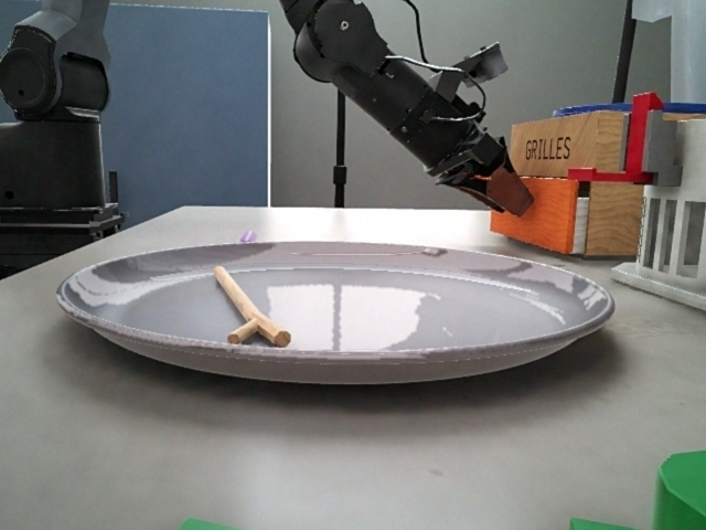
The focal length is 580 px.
[request] The cover at <601, 106>: more than 300 millimetres from the lens or not?
[reply] Yes
[request] need distance the long twig at <280, 334> to the cover at <601, 106>
Use a full sentence.
[reply] Measured in 3D, the distance from the long twig at <280, 334> to the cover at <601, 106> is 414 millimetres.
[request] Give me the depth of the long twig at <280, 334>. Use a full sentence.
[reply] Seen from the camera, the long twig at <280, 334> lies at a depth of 225 millimetres.
[request] Determine whether the surface at <521, 412> is positioned at a distance of less than 80 millimetres from the camera.
[reply] No
